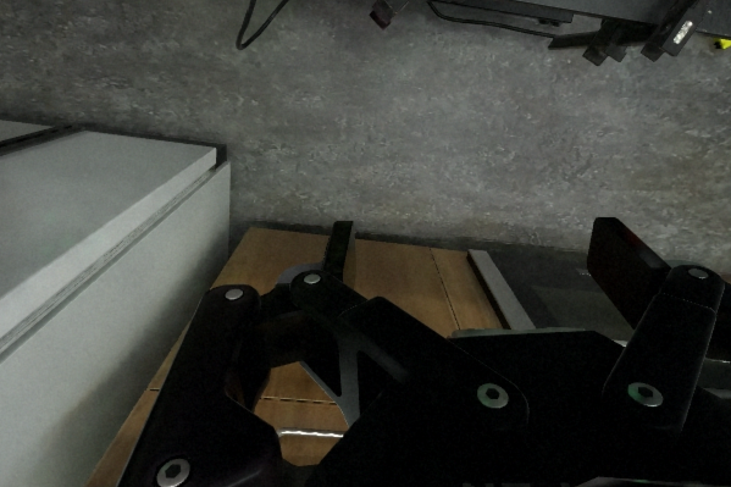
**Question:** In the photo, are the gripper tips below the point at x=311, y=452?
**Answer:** no

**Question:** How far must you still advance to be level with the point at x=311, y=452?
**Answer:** 0.205 meters

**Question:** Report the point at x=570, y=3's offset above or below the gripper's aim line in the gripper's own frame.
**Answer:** up 0.085 meters

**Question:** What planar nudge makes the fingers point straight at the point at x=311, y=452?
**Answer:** left 0.116 meters / down 0.383 meters

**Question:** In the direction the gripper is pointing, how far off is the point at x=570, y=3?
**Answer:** 0.280 meters

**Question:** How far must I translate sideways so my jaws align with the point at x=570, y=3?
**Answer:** right 0.130 meters

